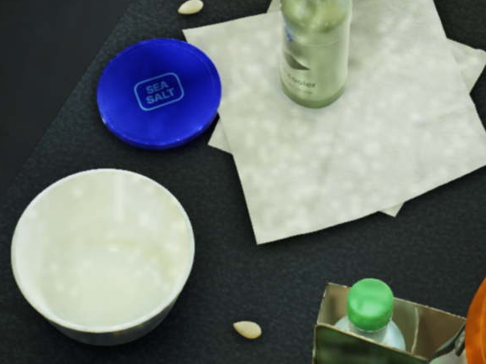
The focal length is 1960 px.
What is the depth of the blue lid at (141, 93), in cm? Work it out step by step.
Real size: about 8.7 cm
Opposite edges: (96, 93), (221, 93)
Size in the image = 221 - 96 = 125 px
Depth = focal length * real size / size in the image = 1960 * 8.7 / 125 = 136.4 cm
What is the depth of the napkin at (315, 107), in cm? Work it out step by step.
Real size: about 16.9 cm
Opposite edges: (227, 139), (454, 59)
Size in the image = sqrt((454 - 227)^2 + (139 - 59)^2) = 241 px
Depth = focal length * real size / size in the image = 1960 * 16.9 / 241 = 137.4 cm
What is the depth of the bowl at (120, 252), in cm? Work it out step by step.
Real size: about 11.5 cm
Opposite edges: (45, 318), (162, 187)
Size in the image = sqrt((162 - 45)^2 + (318 - 187)^2) = 176 px
Depth = focal length * real size / size in the image = 1960 * 11.5 / 176 = 128.1 cm
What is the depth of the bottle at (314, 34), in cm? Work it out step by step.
Real size: about 4.5 cm
Opposite edges: (281, 34), (349, 34)
Size in the image = 349 - 281 = 68 px
Depth = focal length * real size / size in the image = 1960 * 4.5 / 68 = 129.7 cm
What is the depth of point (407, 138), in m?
1.335
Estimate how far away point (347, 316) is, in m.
1.107
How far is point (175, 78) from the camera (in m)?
1.357
